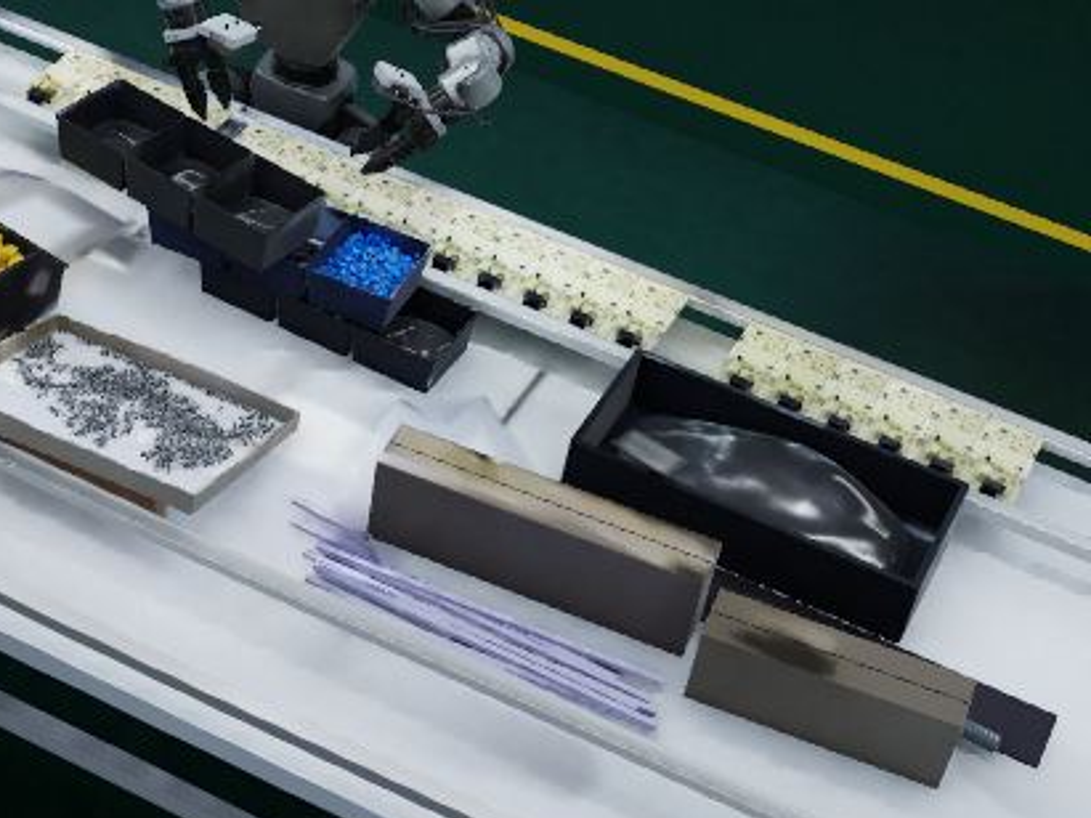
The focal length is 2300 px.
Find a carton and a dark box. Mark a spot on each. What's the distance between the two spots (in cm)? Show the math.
Carton: pixel (765, 659), depth ≈ 244.8 cm
Dark box: pixel (768, 553), depth ≈ 264.2 cm
Difference across the image ≈ 10.7 cm
Depth difference = 264.2 - 244.8 = 19.4 cm
Straight-line distance = √(difference across the image² + depth difference²) = √(10.7² + 19.4²) = 22.2 cm
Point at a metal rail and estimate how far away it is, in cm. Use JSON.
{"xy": [733, 309], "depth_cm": 296.1}
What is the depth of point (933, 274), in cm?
437.0
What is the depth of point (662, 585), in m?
2.51
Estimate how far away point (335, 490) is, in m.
2.71
